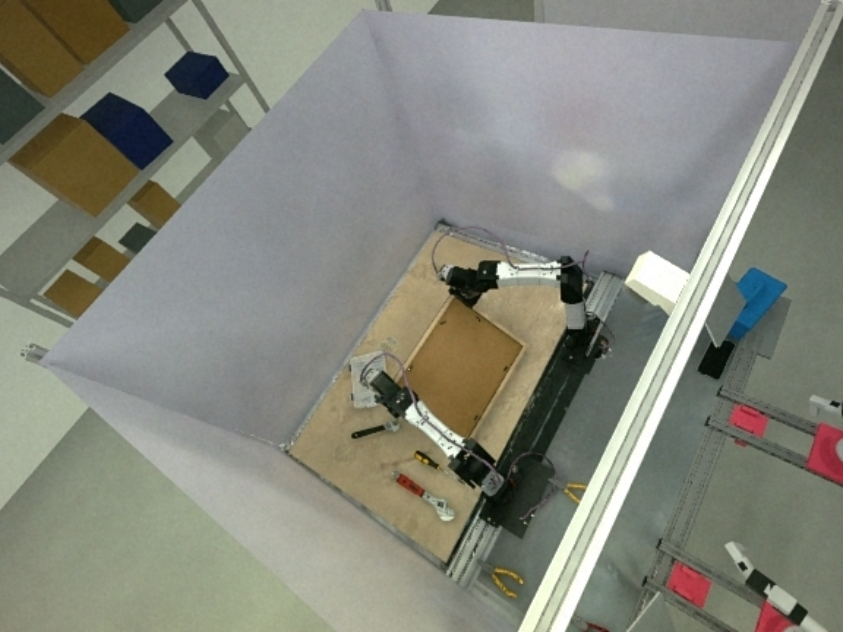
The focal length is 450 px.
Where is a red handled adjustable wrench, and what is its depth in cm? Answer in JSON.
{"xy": [407, 483], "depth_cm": 151.6}
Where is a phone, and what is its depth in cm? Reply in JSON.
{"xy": [713, 356], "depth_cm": 149.4}
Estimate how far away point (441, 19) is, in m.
1.16
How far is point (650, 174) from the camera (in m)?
1.25
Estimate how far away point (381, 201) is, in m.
1.65
